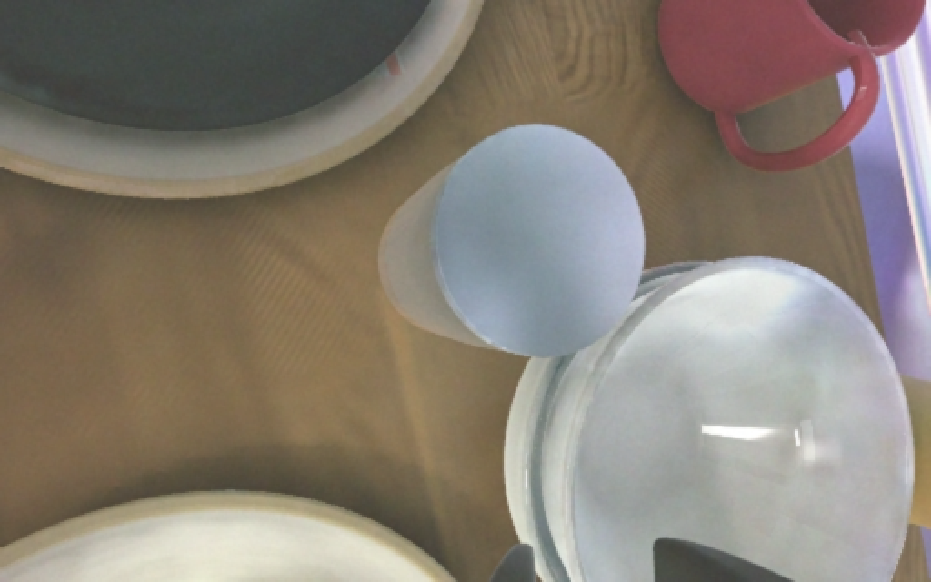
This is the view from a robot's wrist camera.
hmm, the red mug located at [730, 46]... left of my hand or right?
Right.
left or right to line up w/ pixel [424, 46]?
Left.
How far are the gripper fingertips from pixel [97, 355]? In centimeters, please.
19.0 cm.
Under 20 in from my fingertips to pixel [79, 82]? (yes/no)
Yes.
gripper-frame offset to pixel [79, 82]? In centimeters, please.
Left by 15.7 cm / up by 13.3 cm / forward by 6.0 cm.
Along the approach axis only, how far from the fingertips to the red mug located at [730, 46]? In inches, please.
4.8 in.
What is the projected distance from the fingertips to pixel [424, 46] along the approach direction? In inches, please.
4.0 in.
